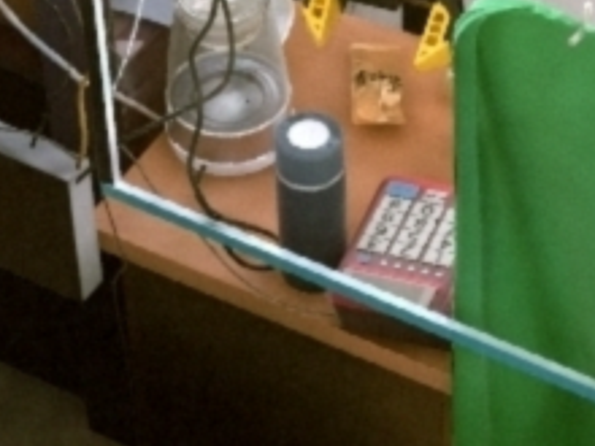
[request] How far from the camera would you say the point at <217, 285> is?
a: 5.23 metres
b: 3.14 metres
[reply] b
[request] Say which is more distant from the camera: the point at <104, 212> or the point at <585, 33>.
a: the point at <104, 212>
b: the point at <585, 33>
[reply] a
[request] Could you estimate how far the point at <317, 185> is from the camera?
a: 1.71 metres
b: 5.28 metres
c: 0.97 metres
d: 3.00 metres
[reply] d
[request] How far would I have to move to get from the point at <585, 33> to the point at <55, 98> in a straight line?
a: 1.39 metres
b: 0.30 metres
c: 0.65 metres
d: 0.14 metres
[reply] c
[request] What's the distance to the point at <563, 282> from the camera position?
a: 11.27 metres
b: 21.98 metres
c: 5.78 metres
d: 2.96 metres
[reply] d
[request] In the actual world, the point at <217, 285> is how far from the point at <317, 185>?
a: 0.10 metres
b: 0.05 metres
c: 0.36 metres
d: 0.19 metres
[reply] d
